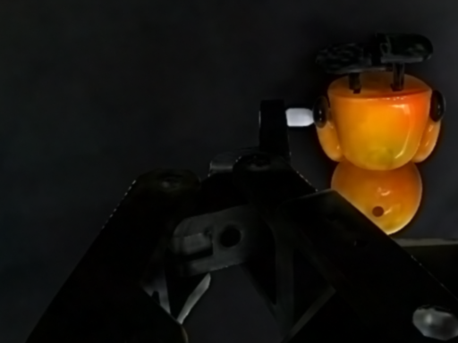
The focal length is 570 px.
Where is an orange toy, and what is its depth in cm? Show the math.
Position in the image: (363, 138)
Opposite edges: (312, 109), (435, 143)
Apparent size = √((435 - 312)² + (143 - 109)²) = 128 px
Physical size ≈ 3.9 cm
Depth = focal length · physical size / apparent size = 570 · 3.9 / 128 = 17.4 cm
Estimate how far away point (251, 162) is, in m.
0.125
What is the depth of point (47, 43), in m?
0.182
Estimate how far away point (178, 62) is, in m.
0.185
